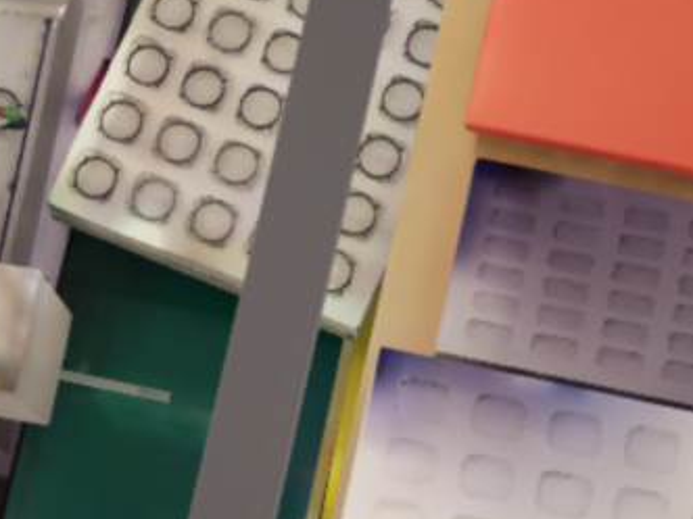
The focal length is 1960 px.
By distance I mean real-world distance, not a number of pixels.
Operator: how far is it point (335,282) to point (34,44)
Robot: 48 centimetres
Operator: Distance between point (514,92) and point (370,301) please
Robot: 45 centimetres
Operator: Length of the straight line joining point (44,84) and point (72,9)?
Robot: 12 centimetres
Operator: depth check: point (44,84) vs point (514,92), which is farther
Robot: Point (44,84)
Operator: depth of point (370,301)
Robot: 208 centimetres
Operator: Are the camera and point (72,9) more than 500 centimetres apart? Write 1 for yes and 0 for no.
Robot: 0
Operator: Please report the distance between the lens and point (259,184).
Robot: 210 centimetres
